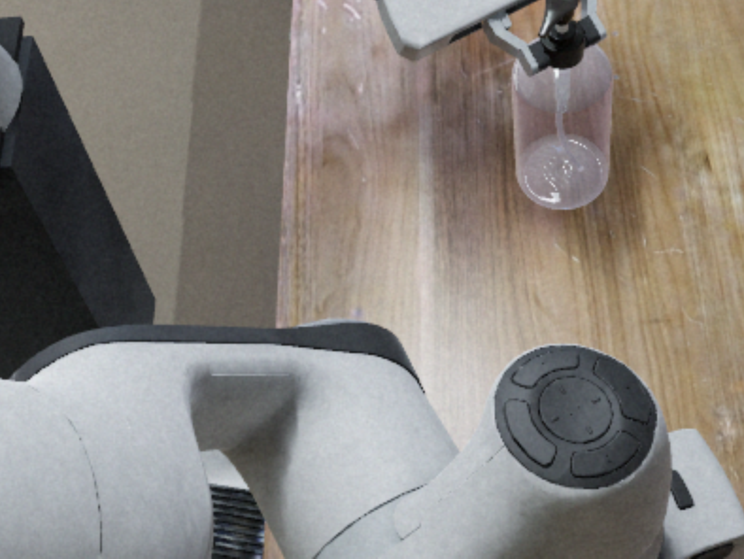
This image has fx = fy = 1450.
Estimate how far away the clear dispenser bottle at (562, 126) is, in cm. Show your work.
True span ≈ 6.9 cm
Endpoints: (514, 126), (611, 126)
Apparent span = 611 - 514 = 97 px
Distance from the camera = focal length · true span / apparent span = 1450 · 6.9 / 97 = 103.1 cm
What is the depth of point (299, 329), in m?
0.68
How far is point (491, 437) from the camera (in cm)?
61.5
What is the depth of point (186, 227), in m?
2.17
